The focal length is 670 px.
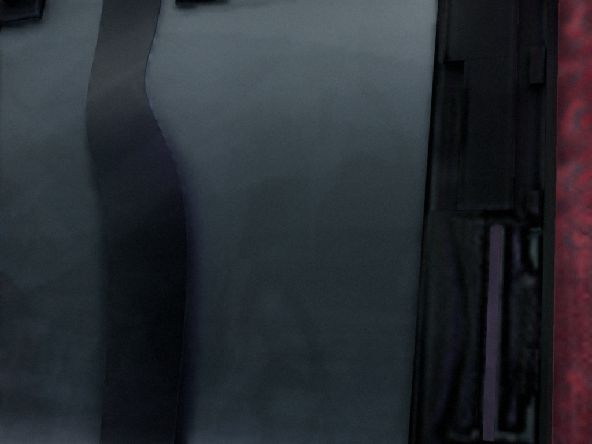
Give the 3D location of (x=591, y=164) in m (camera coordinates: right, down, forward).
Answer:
(0.045, -0.009, 0.101)

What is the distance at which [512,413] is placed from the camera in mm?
94

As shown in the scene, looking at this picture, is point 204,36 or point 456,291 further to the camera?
point 204,36

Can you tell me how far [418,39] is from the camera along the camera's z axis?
11.4 cm

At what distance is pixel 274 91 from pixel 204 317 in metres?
0.042

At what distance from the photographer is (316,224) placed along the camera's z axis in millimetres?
113

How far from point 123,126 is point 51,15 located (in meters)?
0.038

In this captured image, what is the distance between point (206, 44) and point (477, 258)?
0.067 meters

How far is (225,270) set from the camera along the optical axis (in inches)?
4.62

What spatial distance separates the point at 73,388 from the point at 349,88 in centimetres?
7.4

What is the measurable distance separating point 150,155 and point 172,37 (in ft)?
0.085

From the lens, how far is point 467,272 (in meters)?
0.100

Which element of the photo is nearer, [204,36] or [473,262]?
[473,262]

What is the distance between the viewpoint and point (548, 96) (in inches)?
4.00

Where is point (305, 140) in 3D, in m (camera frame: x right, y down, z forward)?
(0.002, -0.014, 0.118)

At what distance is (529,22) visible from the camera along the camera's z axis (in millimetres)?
106

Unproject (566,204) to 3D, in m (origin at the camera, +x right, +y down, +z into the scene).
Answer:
(0.041, -0.003, 0.102)

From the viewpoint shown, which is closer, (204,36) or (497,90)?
(497,90)

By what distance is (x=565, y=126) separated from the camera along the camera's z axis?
0.342 feet

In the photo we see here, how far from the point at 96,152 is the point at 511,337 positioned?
85 mm

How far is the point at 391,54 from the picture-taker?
11.5 cm
